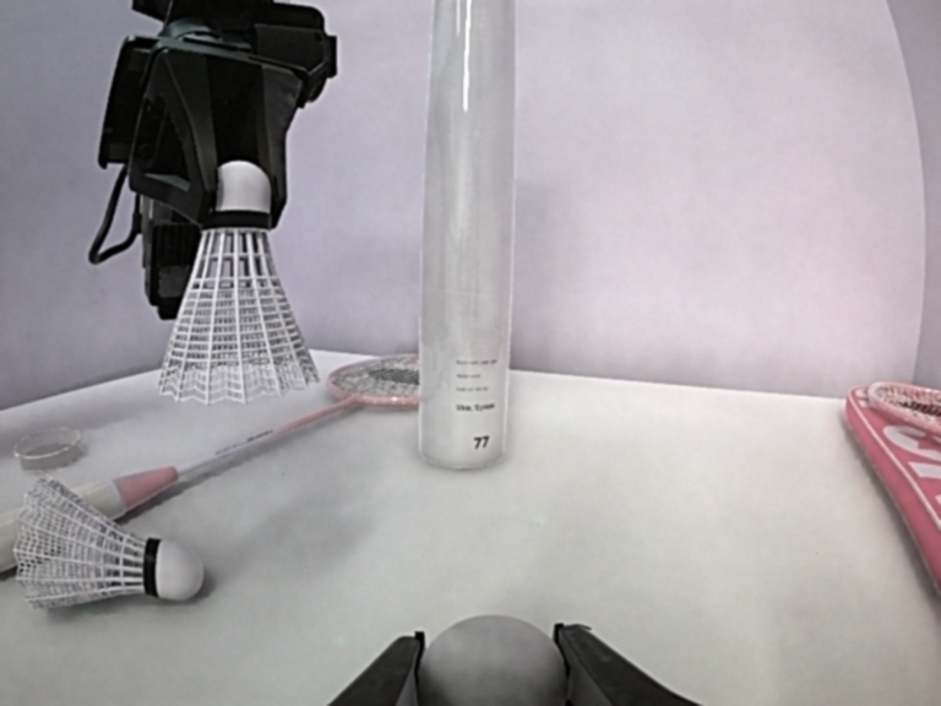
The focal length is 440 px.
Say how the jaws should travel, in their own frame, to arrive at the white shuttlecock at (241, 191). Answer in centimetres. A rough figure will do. left by 8, up by 11, forward by 6
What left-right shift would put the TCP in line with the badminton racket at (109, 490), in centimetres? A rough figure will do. left by 20
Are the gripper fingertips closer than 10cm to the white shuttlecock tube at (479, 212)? Nope.
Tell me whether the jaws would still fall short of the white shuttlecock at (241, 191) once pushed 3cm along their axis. Yep.
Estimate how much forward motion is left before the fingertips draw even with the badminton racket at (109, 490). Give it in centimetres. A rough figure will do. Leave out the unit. 11
